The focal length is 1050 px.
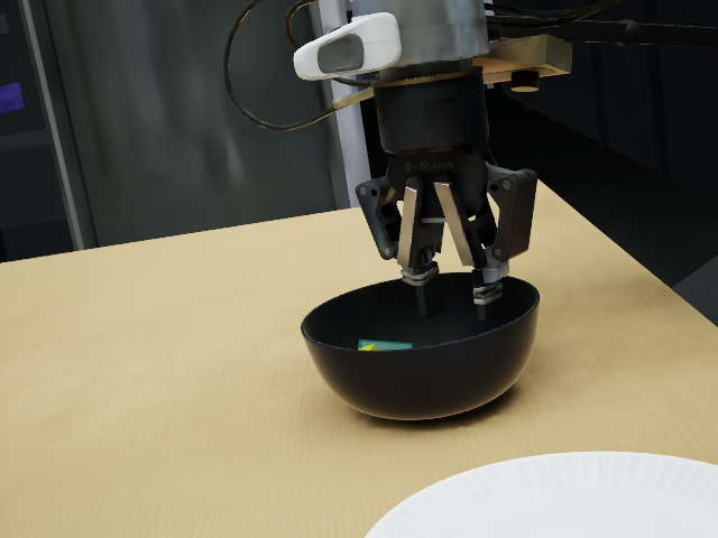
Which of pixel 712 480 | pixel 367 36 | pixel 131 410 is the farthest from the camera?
pixel 131 410

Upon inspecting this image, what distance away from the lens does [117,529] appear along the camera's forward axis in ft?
2.096

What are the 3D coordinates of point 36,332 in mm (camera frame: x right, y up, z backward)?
(-336, -66, -1096)

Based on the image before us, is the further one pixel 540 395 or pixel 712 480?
pixel 540 395

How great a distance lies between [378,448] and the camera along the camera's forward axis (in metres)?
0.693

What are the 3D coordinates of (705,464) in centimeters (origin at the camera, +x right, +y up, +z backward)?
(18.6, -10.5, -56.5)

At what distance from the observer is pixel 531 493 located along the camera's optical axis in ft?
1.894

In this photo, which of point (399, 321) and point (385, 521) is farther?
point (399, 321)

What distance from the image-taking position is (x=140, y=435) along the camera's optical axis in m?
0.779

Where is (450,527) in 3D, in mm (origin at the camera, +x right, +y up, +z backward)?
(48, -137, -556)

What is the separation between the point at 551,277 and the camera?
100.7 centimetres

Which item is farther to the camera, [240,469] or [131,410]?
[131,410]

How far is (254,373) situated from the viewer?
871 millimetres

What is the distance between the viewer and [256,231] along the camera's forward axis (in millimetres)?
1417

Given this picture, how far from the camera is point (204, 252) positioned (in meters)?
1.339

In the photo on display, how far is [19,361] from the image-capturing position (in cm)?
100.5

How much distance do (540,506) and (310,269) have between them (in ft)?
2.085

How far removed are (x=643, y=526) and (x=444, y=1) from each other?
340mm

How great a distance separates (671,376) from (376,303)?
23.1 centimetres

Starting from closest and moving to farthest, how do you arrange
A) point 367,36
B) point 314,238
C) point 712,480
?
1. point 712,480
2. point 367,36
3. point 314,238

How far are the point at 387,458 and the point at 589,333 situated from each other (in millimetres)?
246

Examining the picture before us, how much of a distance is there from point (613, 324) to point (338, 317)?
8.94 inches

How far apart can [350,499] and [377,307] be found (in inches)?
9.01
